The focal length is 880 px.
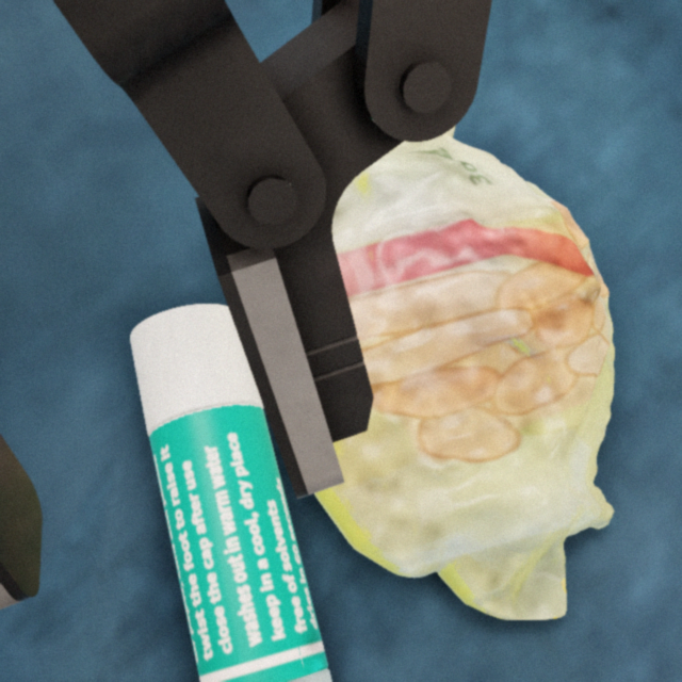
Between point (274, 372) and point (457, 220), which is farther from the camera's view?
point (457, 220)

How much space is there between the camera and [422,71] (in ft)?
0.281

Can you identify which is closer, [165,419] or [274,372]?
[274,372]

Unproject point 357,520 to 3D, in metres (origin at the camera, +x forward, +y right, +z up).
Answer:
(0.183, 0.003, -0.037)

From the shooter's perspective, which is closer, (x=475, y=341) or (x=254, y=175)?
(x=254, y=175)

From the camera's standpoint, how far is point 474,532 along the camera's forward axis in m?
0.179

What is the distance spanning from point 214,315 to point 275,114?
113 mm

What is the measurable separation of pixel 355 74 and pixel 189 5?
0.021 m

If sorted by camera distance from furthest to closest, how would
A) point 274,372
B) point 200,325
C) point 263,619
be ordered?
point 200,325 > point 263,619 > point 274,372

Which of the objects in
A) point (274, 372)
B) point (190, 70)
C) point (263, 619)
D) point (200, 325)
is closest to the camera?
point (190, 70)

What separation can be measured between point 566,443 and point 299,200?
0.365 feet

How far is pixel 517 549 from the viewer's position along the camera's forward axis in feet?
0.592

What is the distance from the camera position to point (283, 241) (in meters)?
0.093

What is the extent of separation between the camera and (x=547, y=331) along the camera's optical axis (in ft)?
0.611

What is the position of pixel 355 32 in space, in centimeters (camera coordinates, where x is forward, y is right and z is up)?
(9.1, 0.2, 3.2)

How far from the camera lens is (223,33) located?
0.080m

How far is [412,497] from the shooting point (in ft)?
0.592

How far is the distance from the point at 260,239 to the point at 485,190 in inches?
4.46

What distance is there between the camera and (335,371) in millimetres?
111

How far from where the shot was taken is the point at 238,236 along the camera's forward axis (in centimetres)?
9.1

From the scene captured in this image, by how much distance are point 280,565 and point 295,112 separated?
0.366 ft

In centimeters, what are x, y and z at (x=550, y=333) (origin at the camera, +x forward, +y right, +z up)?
(18.6, 4.4, 0.2)
